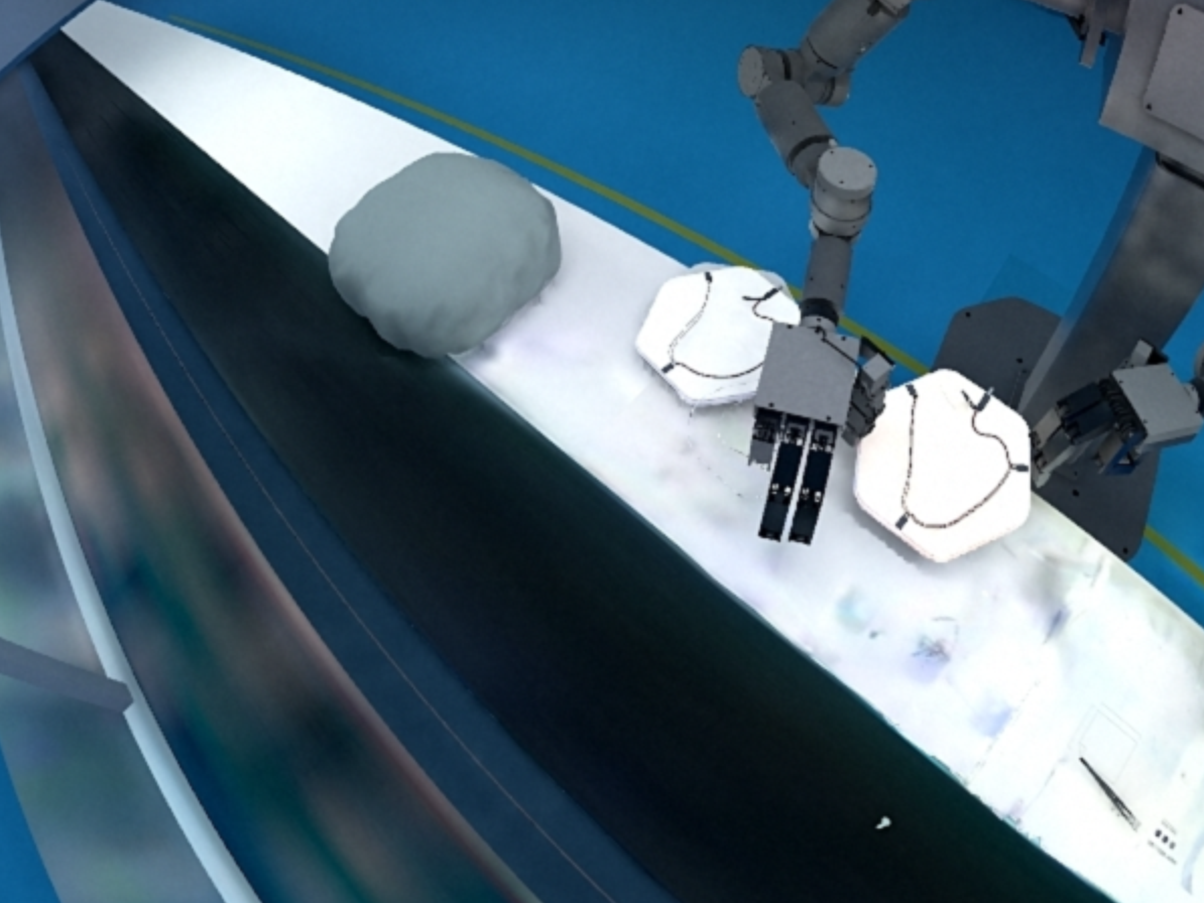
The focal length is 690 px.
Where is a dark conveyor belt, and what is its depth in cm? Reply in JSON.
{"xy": [761, 857], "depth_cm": 59.1}
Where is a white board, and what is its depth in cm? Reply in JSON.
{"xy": [969, 458], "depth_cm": 68.6}
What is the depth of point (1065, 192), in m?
1.745
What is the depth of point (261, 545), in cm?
93.7
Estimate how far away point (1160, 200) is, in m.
0.547
